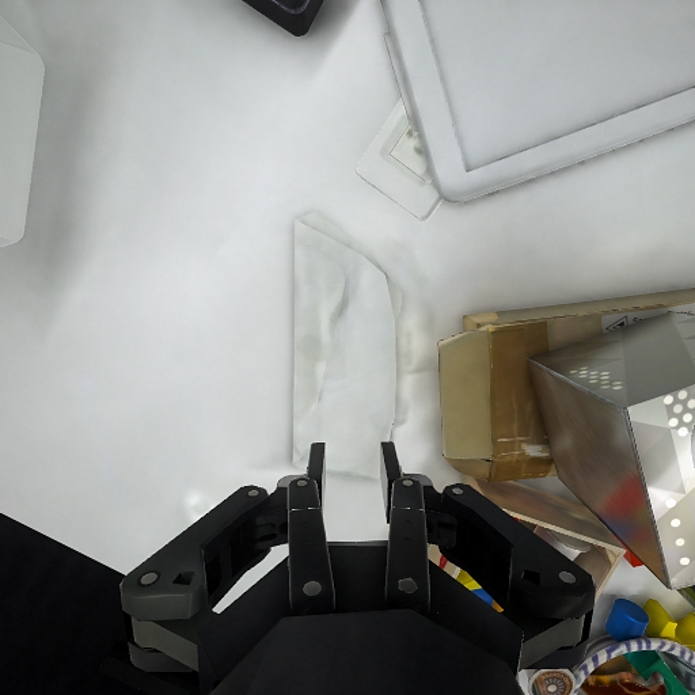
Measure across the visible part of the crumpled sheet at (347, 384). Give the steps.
True size ~ 22.1 cm
Endpoints: (347, 476), (349, 234)
Size in the image = sqrt((349 - 347)**2 + (476 - 234)**2) = 242 px
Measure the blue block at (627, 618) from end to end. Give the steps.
True size ~ 4.3 cm
Endpoints: (618, 641), (635, 602)
Size in the image = sqrt((635 - 618)**2 + (641 - 602)**2) = 43 px
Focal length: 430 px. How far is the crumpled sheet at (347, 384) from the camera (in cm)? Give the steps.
Distance = focal length * true size / size in the image = 430 * 22.1 / 242 = 39.3 cm
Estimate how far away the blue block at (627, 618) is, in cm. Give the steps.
Distance = focal length * true size / size in the image = 430 * 4.3 / 43 = 43.0 cm
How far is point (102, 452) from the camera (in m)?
0.412
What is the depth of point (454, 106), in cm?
33.6
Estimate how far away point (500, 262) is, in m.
0.370
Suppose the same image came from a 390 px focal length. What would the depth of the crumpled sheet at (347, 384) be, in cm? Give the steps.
Distance = focal length * true size / size in the image = 390 * 22.1 / 242 = 35.6 cm
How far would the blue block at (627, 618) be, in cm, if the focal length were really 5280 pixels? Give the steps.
Distance = focal length * true size / size in the image = 5280 * 4.3 / 43 = 528.0 cm
